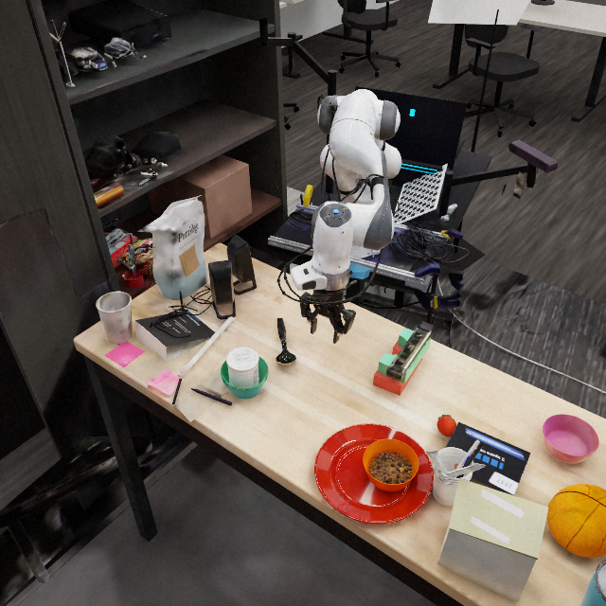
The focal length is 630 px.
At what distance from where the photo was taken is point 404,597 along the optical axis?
2.19 m

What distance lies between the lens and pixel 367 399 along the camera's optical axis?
157.1 centimetres

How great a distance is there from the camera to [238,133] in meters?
2.44

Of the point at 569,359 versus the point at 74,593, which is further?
the point at 569,359

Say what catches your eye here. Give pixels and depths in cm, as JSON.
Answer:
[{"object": "pink paper", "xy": [163, 383], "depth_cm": 161.0}, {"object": "box", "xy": [504, 525], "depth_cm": 113.2}]

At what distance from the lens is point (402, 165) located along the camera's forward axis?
97.65 inches

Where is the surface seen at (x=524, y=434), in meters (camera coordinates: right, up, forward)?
(0.519, -0.308, 1.485)

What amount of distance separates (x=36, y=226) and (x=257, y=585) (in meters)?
1.42

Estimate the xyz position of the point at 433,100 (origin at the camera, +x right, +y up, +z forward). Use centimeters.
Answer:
(49.6, 77.0, 240.8)

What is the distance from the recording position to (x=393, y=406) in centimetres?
155.2

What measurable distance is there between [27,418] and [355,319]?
1.67m

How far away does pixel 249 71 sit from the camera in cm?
249.2

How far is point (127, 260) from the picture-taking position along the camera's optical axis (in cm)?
228.0

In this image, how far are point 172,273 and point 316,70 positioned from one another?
95.0cm

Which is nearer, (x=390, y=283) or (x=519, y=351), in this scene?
(x=390, y=283)

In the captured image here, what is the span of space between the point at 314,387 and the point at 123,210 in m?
1.41

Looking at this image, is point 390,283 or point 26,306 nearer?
point 26,306

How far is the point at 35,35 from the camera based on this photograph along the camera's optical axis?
5.264 feet
